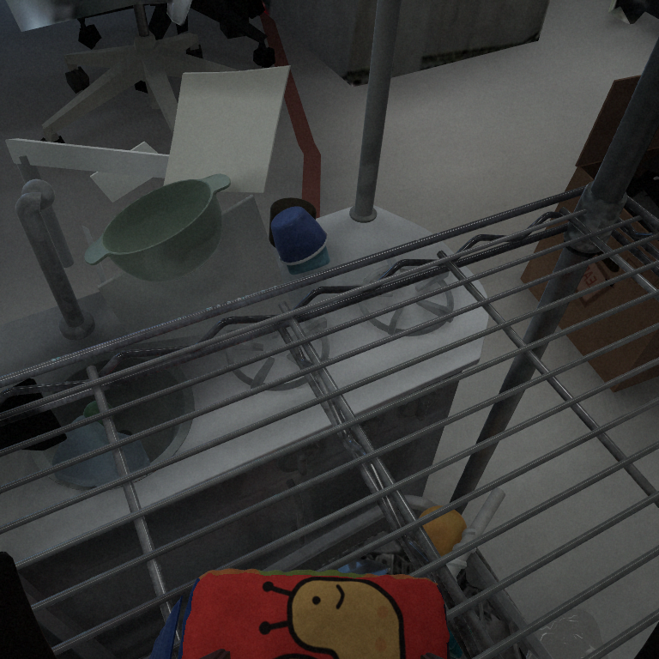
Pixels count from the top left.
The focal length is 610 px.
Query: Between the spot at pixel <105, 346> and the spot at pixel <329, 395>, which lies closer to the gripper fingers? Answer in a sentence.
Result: The spot at pixel <329, 395> is nearer.
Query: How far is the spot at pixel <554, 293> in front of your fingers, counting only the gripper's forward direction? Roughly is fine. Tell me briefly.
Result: 15 inches in the pointing direction.
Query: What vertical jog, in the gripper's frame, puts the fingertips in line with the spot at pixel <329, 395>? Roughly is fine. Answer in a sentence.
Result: It's 1 inch down.
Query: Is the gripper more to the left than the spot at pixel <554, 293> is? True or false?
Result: true
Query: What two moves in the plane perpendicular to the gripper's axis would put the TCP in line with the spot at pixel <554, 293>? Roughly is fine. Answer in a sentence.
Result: It's 7 inches right and 1 inch down.
